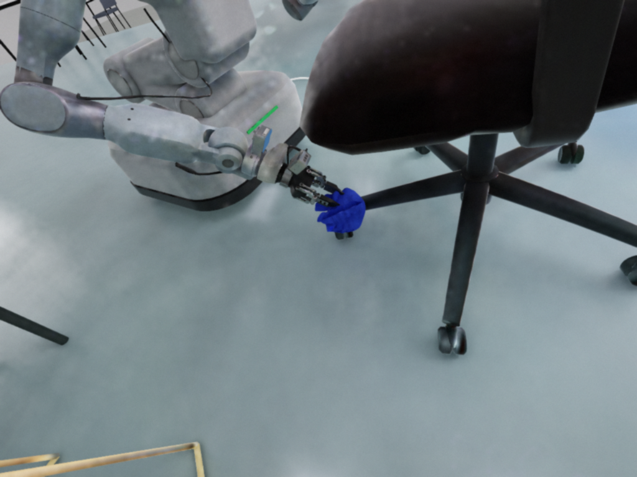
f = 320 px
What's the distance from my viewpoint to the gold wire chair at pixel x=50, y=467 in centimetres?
37.5 centimetres.
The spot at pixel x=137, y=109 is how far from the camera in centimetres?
67.6 centimetres.
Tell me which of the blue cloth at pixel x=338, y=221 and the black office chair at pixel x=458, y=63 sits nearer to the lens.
The black office chair.
